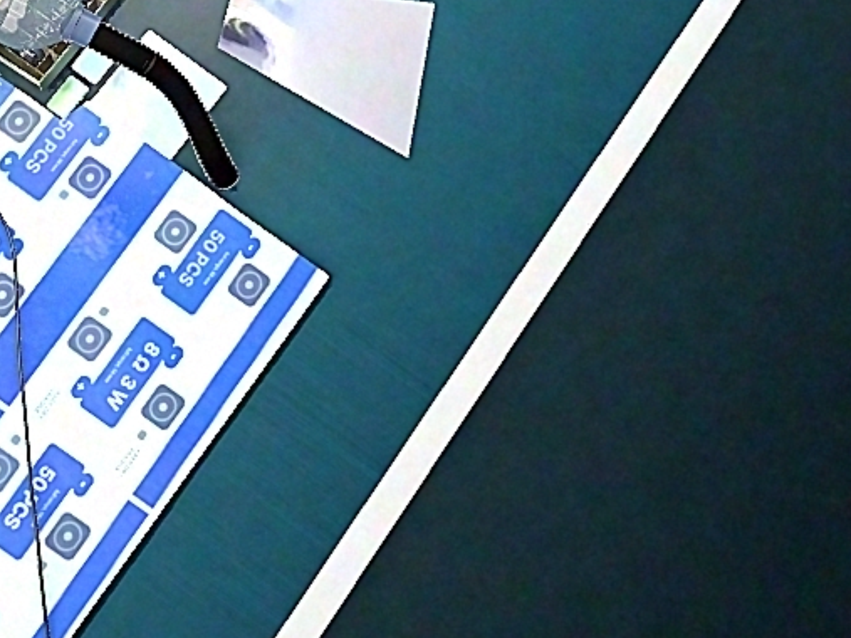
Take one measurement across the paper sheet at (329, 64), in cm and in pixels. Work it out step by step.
Actual span ≈ 37.6 cm
Opposite edges: (218, 45), (421, 80)
Span in pixels = √((421 - 218)² + (80 - 45)²) = 206 px
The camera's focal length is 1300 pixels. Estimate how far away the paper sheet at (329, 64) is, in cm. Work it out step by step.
Distance from the camera = focal length × actual span / span in pixels = 1300 × 37.6 / 206 = 237.3 cm
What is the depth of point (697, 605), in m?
2.332
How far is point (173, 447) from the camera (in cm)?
220.2
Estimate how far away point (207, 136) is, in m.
2.247
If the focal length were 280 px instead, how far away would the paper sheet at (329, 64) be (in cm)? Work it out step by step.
Distance from the camera = focal length × actual span / span in pixels = 280 × 37.6 / 206 = 51.1 cm
